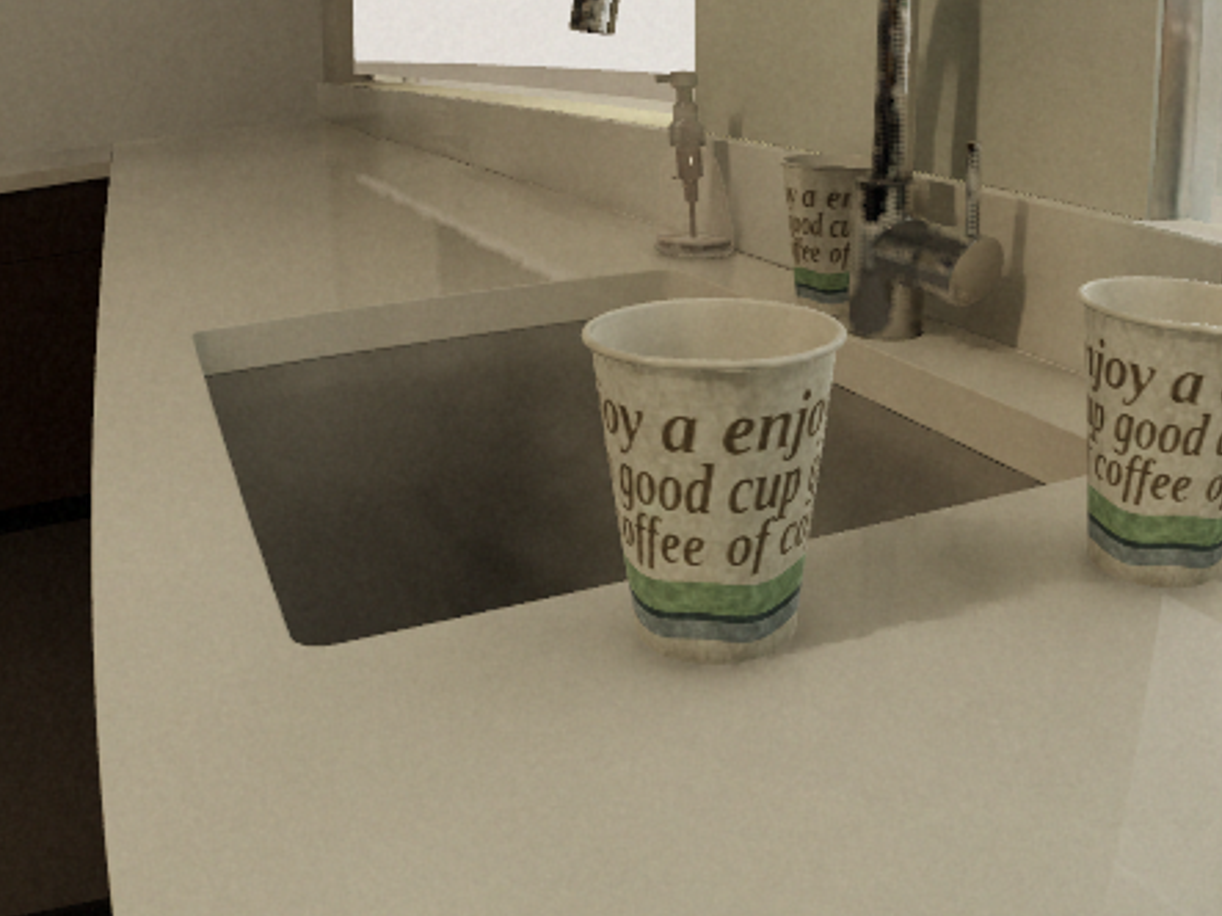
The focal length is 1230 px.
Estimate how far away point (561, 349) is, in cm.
96.2
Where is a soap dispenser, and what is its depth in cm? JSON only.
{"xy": [688, 161], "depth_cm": 109.6}
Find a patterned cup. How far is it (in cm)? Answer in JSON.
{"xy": [1168, 373], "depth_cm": 44.2}
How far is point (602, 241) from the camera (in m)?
1.205
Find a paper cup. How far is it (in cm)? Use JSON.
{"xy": [715, 489], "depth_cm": 39.1}
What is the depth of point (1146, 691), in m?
0.407
